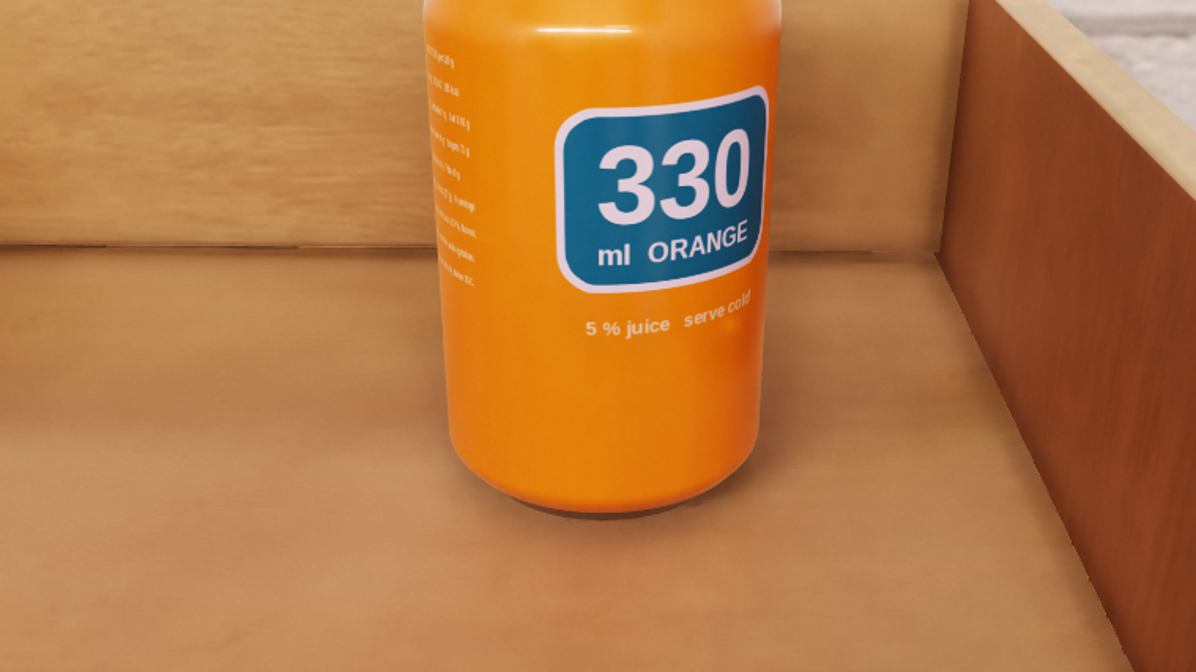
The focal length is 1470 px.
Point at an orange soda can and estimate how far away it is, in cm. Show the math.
Position in the image: (609, 316)
Opposite edges: (435, 210), (770, 210)
Size in pixels = 770 - 435 = 335 px
True size ≈ 6.3 cm
Distance = focal length × true size / size in pixels = 1470 × 6.3 / 335 = 27.6 cm
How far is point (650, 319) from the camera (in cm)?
26.8
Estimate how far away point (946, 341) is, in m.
0.37
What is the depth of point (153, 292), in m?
0.41
